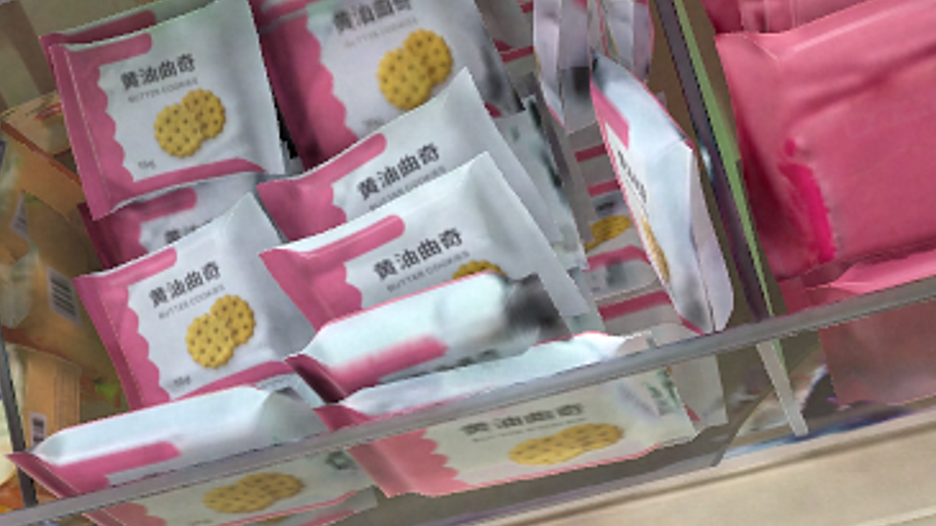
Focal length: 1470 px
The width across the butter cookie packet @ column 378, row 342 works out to 0.022 meters.
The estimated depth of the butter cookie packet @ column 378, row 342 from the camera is 0.387 meters.
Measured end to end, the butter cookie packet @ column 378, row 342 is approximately 0.072 meters.
